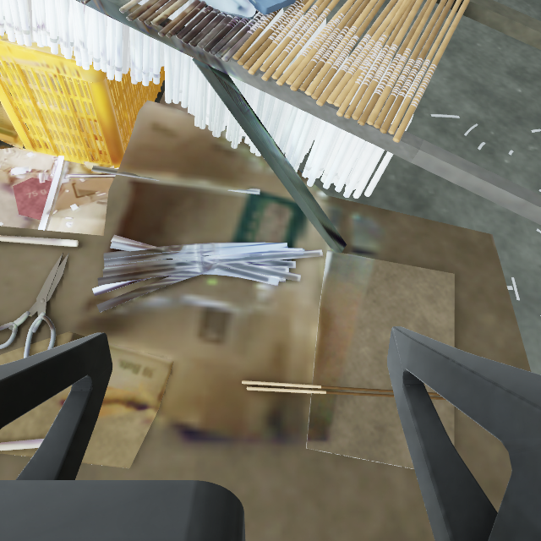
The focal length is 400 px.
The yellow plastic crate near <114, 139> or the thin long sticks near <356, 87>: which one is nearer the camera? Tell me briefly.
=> The thin long sticks, I think.
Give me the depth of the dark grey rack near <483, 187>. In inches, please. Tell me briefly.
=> That's 21.4 inches.
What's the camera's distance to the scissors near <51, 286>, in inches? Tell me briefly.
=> Roughly 26.5 inches from the viewpoint.
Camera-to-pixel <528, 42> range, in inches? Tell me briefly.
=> Close to 29.8 inches.
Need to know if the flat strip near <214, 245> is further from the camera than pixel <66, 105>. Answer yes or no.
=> No
